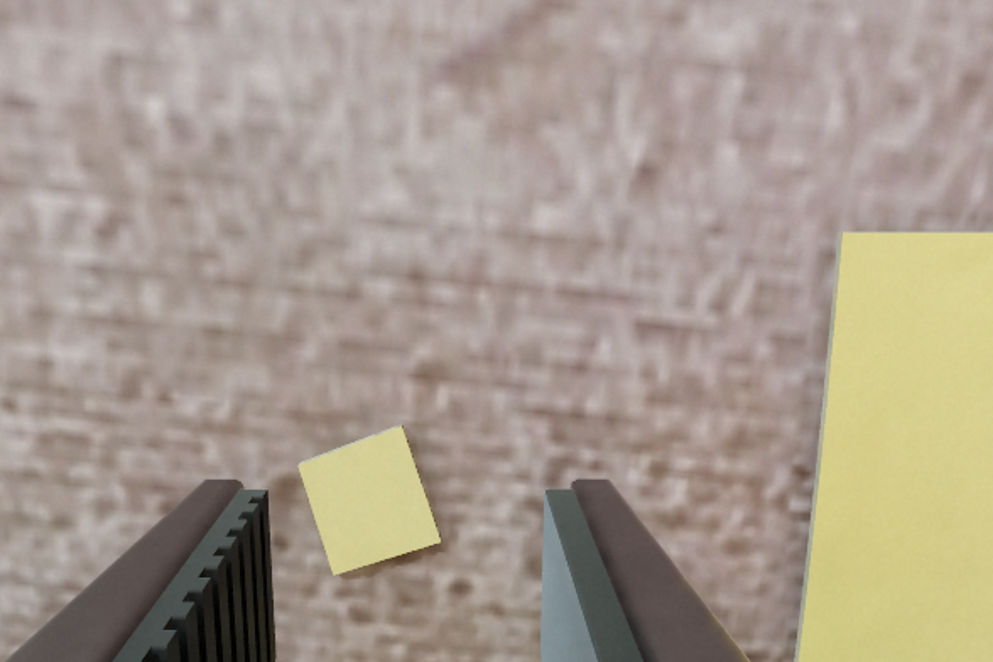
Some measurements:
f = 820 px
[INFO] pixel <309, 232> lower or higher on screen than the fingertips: Higher.
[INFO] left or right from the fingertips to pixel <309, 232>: Left.
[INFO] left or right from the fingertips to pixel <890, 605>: Right.
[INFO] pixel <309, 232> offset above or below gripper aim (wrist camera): Up 36 millimetres.
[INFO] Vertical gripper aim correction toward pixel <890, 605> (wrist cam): Down.
